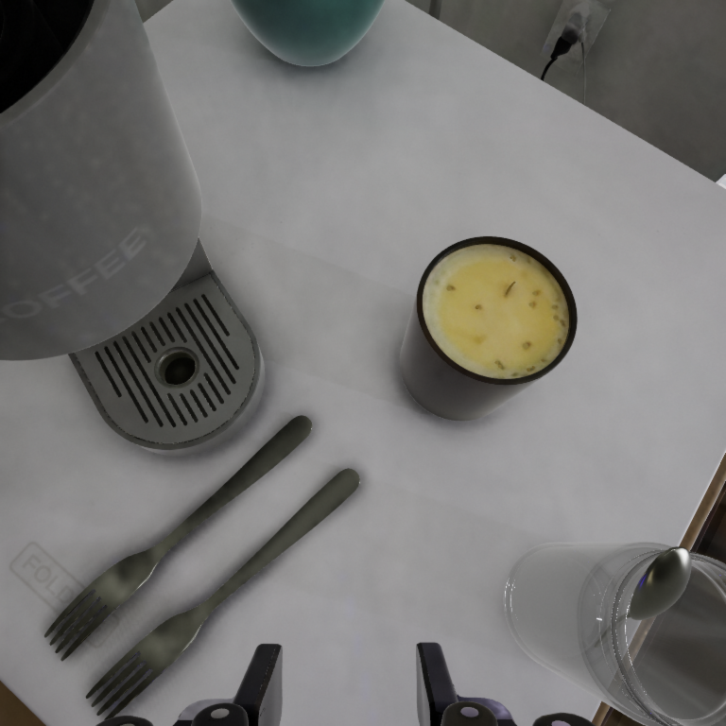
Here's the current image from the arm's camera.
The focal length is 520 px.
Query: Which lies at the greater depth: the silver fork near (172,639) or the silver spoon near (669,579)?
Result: silver fork
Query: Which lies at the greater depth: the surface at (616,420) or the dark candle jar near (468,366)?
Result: surface at (616,420)
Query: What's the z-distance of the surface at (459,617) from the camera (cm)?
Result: 32.6
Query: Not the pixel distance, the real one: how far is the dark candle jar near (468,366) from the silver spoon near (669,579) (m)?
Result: 0.128
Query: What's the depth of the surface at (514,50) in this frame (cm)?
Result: 89.4
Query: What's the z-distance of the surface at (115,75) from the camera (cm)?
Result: 11.3
